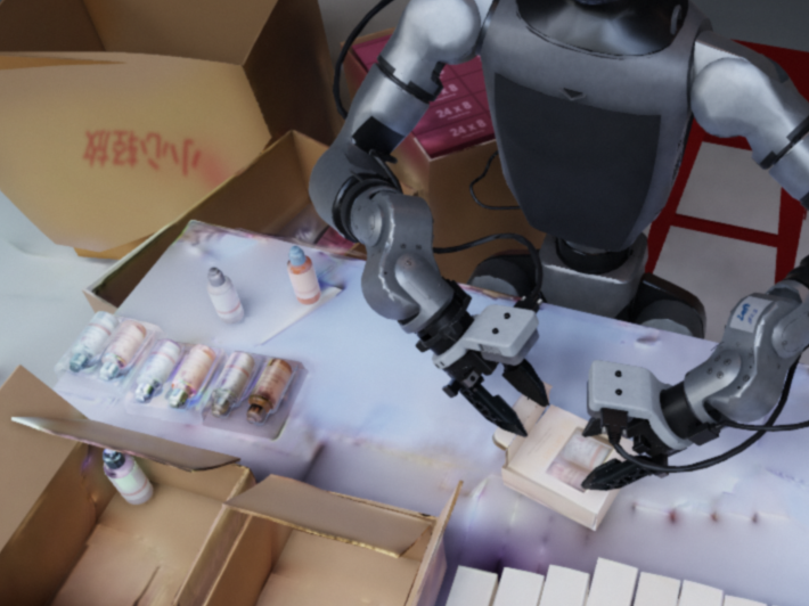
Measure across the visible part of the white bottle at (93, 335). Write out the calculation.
Physical span ≈ 7.7 cm
Opposite edges: (69, 369), (110, 314)
Span in pixels = √((110 − 69)² + (369 − 314)²) = 69 px
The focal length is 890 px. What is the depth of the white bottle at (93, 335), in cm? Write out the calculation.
Depth = focal length × physical span ÷ span in pixels = 890 × 7.7 ÷ 69 = 99.3 cm
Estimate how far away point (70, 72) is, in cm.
173.8
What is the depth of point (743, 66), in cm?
77.5
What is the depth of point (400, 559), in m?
0.852
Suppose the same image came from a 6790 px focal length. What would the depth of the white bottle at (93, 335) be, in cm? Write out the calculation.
Depth = focal length × physical span ÷ span in pixels = 6790 × 7.7 ÷ 69 = 757.7 cm
